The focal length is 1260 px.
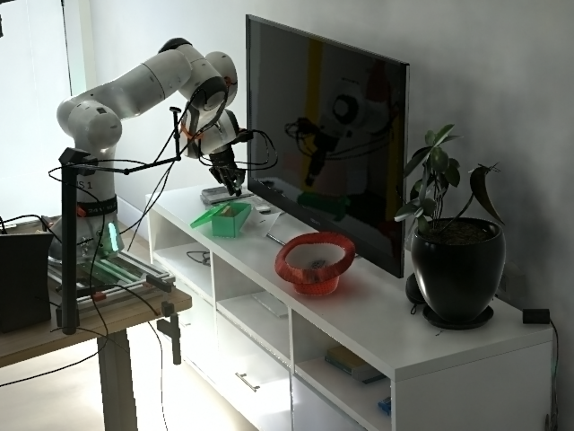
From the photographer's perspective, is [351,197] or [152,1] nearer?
[351,197]

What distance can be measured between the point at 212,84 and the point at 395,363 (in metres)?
0.875

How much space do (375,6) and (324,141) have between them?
427 mm

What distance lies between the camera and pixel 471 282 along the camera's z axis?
3.026m

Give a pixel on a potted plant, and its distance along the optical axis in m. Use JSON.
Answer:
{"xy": [439, 262], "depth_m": 3.018}

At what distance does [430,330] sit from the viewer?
3.100 meters

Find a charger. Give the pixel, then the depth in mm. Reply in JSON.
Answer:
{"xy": [543, 318], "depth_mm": 3093}

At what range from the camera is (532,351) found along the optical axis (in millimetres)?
3076

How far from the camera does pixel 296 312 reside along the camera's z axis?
338.0cm

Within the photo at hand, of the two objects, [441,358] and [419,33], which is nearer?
[441,358]

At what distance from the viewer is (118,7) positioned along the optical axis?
553.5 cm

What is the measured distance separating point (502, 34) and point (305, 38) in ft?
2.215

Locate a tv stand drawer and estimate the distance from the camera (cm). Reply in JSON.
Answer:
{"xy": [243, 355], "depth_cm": 373.7}

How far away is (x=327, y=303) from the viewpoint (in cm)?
329.6

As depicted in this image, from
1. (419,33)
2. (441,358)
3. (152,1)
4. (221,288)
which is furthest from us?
(152,1)

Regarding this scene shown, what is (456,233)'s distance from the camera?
311.8cm

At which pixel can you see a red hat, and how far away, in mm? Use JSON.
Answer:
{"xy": [324, 279], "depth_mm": 3277}

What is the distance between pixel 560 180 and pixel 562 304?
319mm

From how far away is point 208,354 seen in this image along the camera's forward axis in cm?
402.6

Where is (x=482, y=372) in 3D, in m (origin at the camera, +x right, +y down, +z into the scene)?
(0.467, 0.374, 3.021)

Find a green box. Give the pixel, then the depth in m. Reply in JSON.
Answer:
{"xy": [222, 223], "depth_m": 3.827}

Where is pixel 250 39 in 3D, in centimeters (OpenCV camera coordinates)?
(-11.4, -55.1, 396.8)
